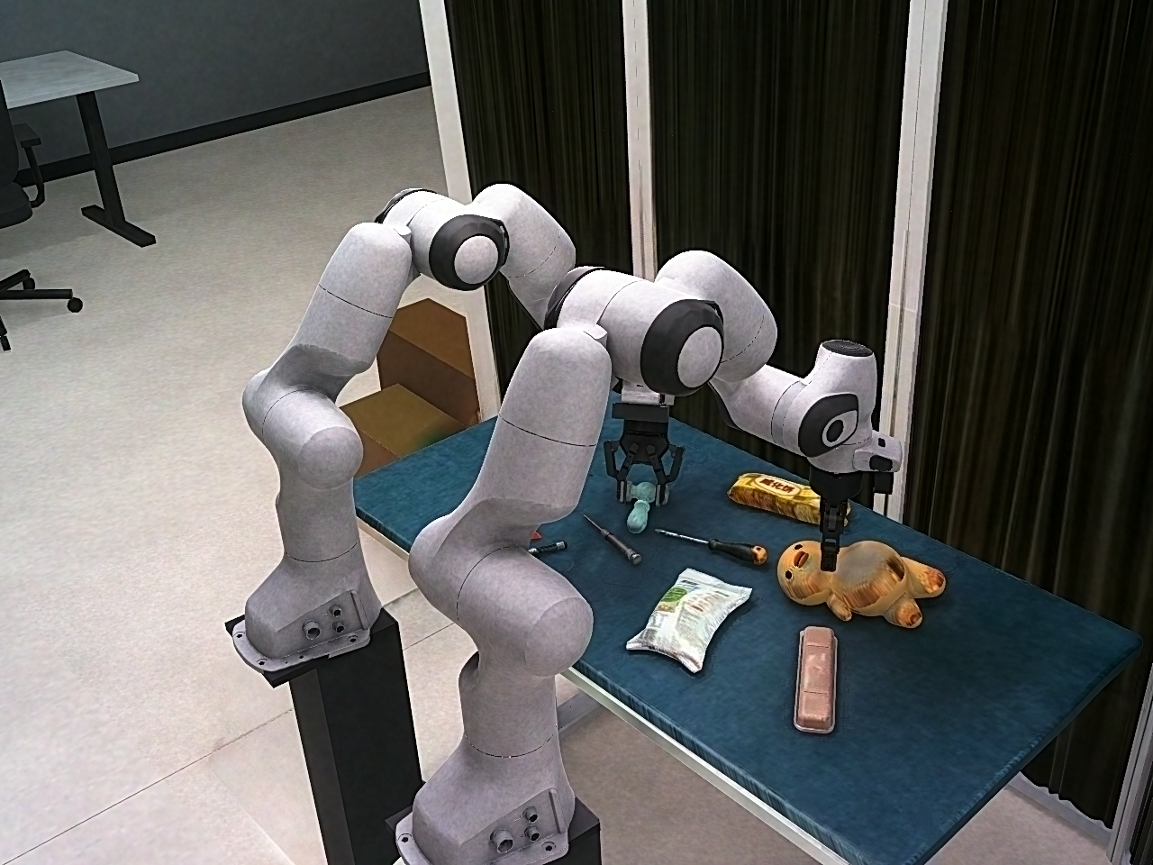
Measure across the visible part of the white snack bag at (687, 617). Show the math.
True size ≈ 9.3 cm
Endpoints: (661, 600), (713, 634)
Size in the image = √((713 − 661)² + (634 − 600)²) = 62 px
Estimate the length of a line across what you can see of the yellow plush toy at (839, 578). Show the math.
True size ≈ 24.6 cm
Endpoints: (777, 571), (943, 590)
Size in the image = √((943 − 777)² + (590 − 571)²) = 167 px
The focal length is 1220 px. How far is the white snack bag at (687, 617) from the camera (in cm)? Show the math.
Depth = focal length × true size / size in the image = 1220 × 9.3 / 62 = 183.0 cm
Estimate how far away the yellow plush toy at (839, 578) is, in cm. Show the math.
Depth = focal length × true size / size in the image = 1220 × 24.6 / 167 = 179.7 cm
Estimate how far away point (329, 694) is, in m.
1.821
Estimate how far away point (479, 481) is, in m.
1.301
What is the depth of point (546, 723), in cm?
139.5
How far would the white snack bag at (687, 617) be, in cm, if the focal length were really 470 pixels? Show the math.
Depth = focal length × true size / size in the image = 470 × 9.3 / 62 = 70.5 cm
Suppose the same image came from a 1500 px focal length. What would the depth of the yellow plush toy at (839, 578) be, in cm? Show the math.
Depth = focal length × true size / size in the image = 1500 × 24.6 / 167 = 221.0 cm
